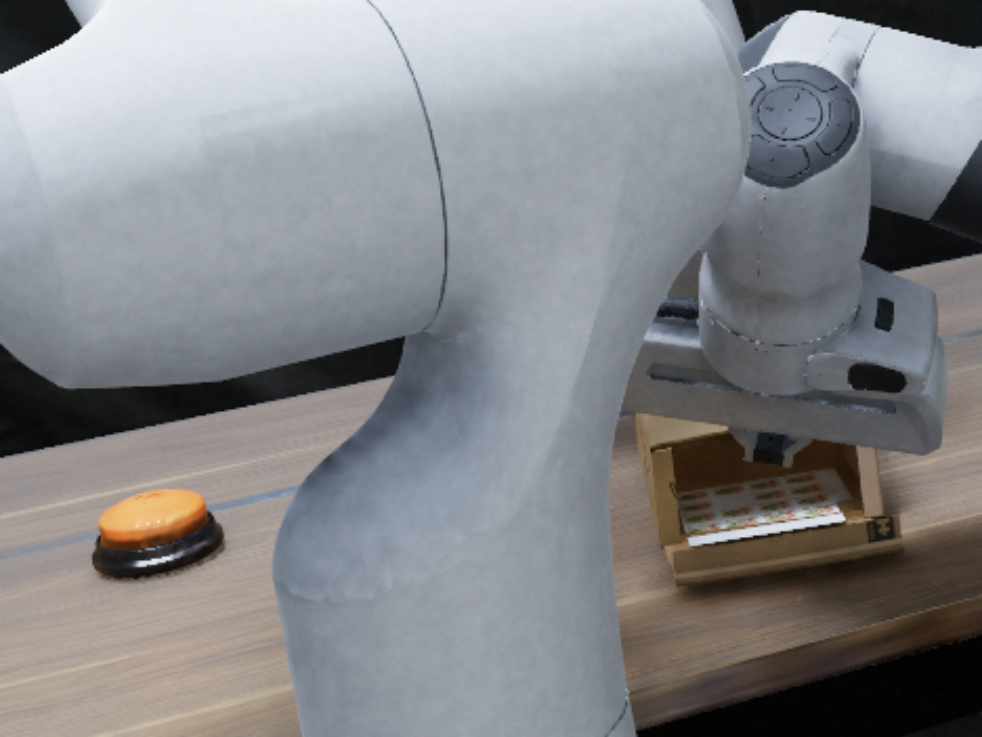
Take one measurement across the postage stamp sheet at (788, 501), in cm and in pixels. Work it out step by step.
True span ≈ 11.2 cm
Edge pixels: (682, 519), (849, 492)
Apparent span = √((849 - 682)² + (519 - 492)²) = 169 px
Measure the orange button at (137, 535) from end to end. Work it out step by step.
True span ≈ 7.9 cm
Edge pixels: (96, 546), (213, 517)
Apparent span = √((213 - 96)² + (546 - 517)²) = 121 px
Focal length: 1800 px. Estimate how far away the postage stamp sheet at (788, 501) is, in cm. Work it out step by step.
Depth = focal length · true span / apparent span = 1800 · 11.2 / 169 = 119.3 cm
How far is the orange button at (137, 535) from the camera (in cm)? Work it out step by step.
Depth = focal length · true span / apparent span = 1800 · 7.9 / 121 = 117.5 cm
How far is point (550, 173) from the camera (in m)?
0.546
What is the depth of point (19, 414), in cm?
158.3
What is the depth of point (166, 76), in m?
0.507
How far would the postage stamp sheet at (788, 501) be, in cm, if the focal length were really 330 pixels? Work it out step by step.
Depth = focal length · true span / apparent span = 330 · 11.2 / 169 = 21.9 cm
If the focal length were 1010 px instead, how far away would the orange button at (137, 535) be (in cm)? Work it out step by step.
Depth = focal length · true span / apparent span = 1010 · 7.9 / 121 = 65.9 cm
